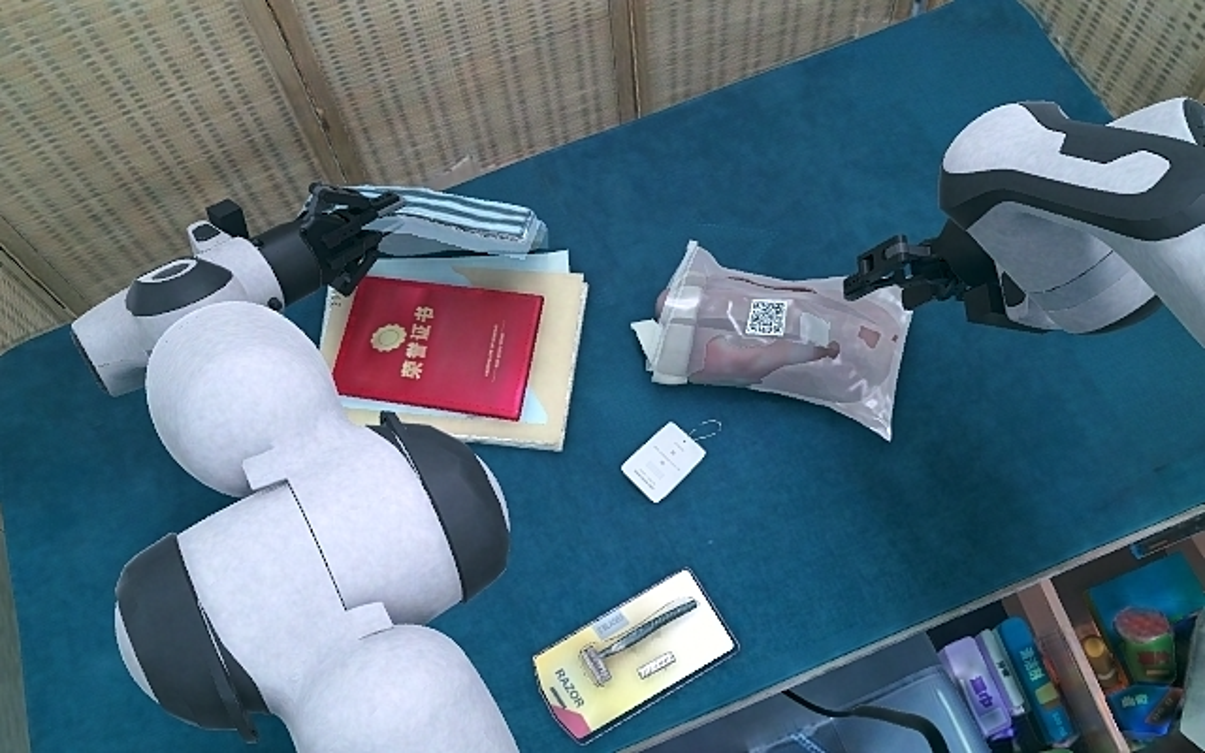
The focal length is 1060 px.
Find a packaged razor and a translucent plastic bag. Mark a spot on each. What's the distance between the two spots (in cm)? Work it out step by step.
Packaged razor: pixel (641, 646), depth ≈ 107.0 cm
Translucent plastic bag: pixel (818, 322), depth ≈ 112.4 cm
Gap across the image ≈ 37.9 cm
Depth gap = 112.4 - 107.0 = 5.4 cm
Distance = sqrt(gap across the image^2 + depth gap^2) = sqrt(37.9^2 + 5.4^2) = 38.3 cm
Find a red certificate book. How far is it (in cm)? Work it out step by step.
Position in the image: (426, 356)
Edge pixels: (344, 331), (532, 359)
Size in pixels = sqrt((532 - 344)^2 + (359 - 331)^2) = 190 px
True size ≈ 22.4 cm
Distance = focal length * true size / size in pixels = 1060 * 22.4 / 190 = 125.0 cm
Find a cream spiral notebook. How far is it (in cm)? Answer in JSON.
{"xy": [571, 288], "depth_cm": 124.4}
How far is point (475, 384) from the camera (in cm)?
119.2
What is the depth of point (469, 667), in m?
0.547
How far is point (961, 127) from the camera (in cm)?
132.7
